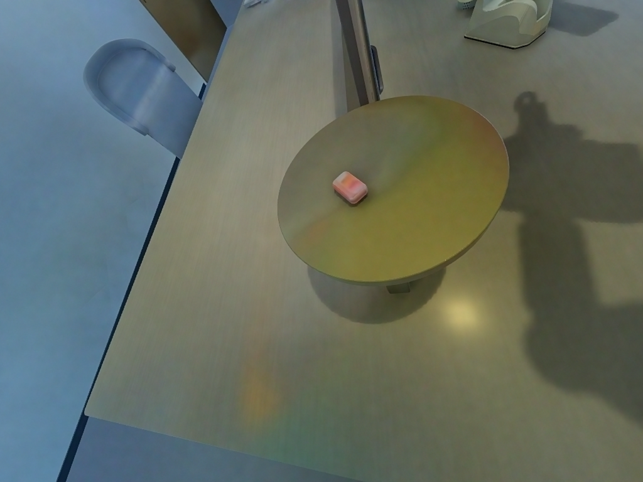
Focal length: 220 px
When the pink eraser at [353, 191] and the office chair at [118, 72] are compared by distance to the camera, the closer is the pink eraser.
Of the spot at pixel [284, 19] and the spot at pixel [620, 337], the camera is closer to the spot at pixel [620, 337].
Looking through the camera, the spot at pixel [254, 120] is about 60.6 cm away.
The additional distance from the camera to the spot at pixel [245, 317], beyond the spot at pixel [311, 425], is 9.7 cm.
